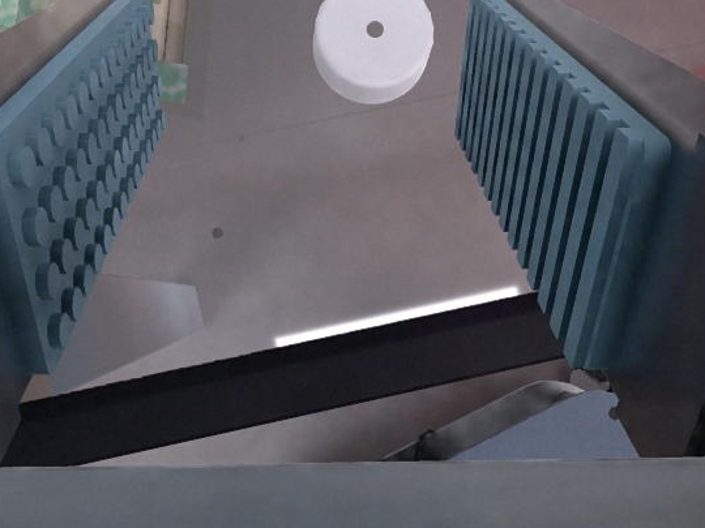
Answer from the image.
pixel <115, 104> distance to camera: 80 mm
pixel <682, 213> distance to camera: 52 mm
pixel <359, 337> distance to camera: 173 mm
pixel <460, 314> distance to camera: 175 mm
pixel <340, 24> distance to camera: 177 mm
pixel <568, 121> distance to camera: 66 mm
